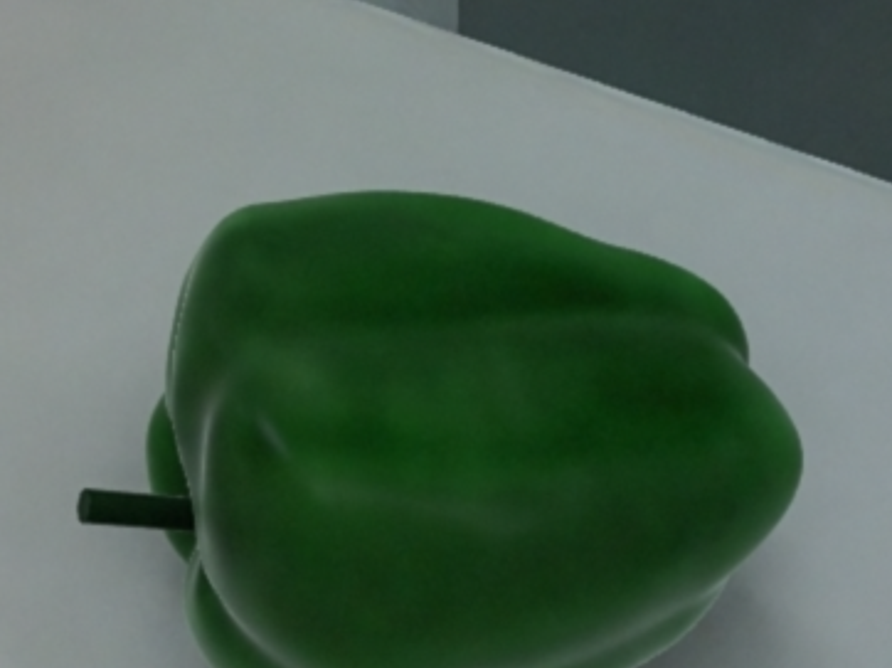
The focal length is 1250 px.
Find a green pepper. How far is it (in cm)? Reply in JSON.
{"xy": [462, 555], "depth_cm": 14.3}
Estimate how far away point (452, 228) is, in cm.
17.5
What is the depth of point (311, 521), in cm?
13.9
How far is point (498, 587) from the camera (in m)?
0.14
